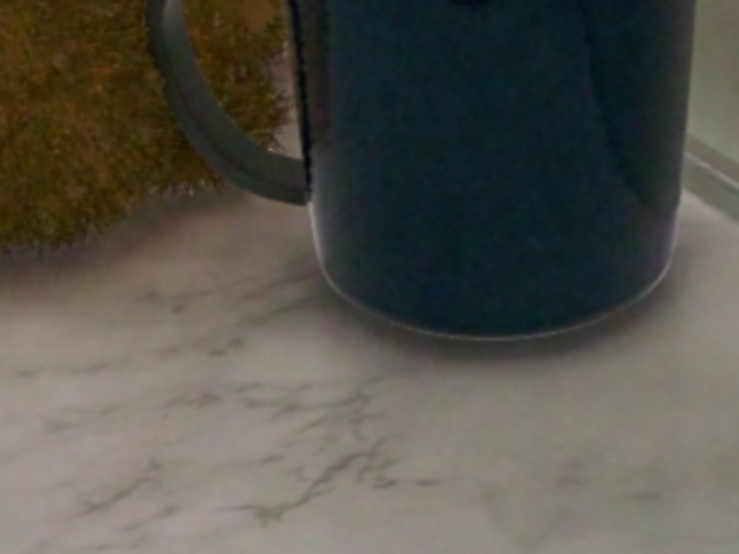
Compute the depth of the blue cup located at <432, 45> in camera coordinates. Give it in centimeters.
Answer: 33.6
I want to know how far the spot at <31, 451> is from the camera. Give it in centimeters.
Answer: 35.0
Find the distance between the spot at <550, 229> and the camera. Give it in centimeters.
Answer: 35.7
